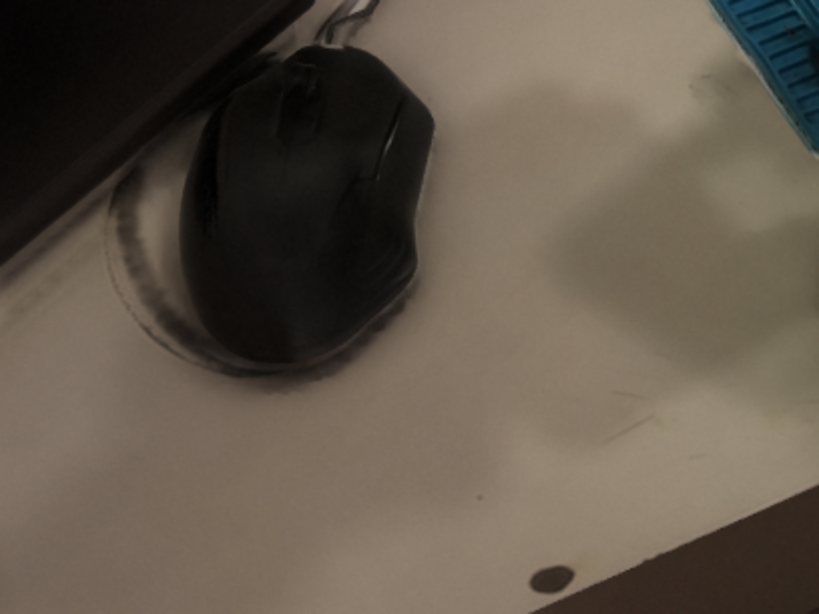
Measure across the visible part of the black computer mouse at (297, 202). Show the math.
Real size: about 6.9 cm
Edge pixels: (182, 187), (415, 218)
Size in pixels = sqrt((415 - 182)^2 + (218 - 187)^2) = 235 px
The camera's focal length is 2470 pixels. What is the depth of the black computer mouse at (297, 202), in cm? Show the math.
Distance from the camera = focal length * real size / size in pixels = 2470 * 6.9 / 235 = 72.5 cm
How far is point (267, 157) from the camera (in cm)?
71.9
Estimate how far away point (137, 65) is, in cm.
75.7
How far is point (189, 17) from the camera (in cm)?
76.8
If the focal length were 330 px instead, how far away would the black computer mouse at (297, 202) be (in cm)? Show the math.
Distance from the camera = focal length * real size / size in pixels = 330 * 6.9 / 235 = 9.7 cm
